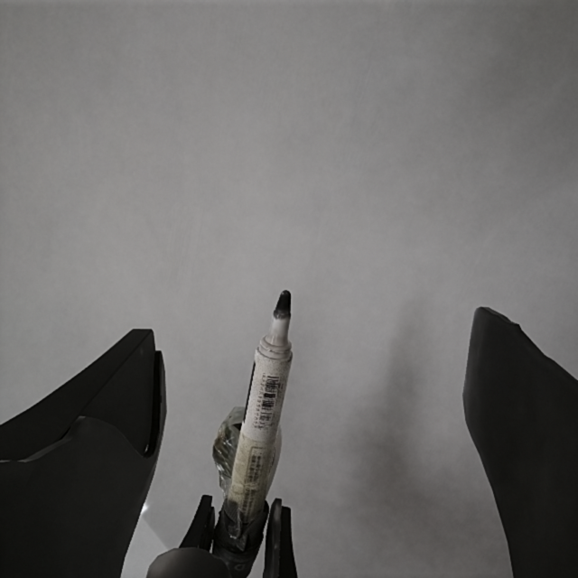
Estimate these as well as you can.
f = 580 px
lens-to-surface at (185,172) distance: 27.1 centimeters
the whiteboard marker at (243,466) depth from viewpoint: 23.6 centimeters
range offset the surface at (255,20) behind the surface at (522,396): 13.1 centimeters
proximity winner the surface at (107,406) vs the surface at (154,131): The surface at (107,406)
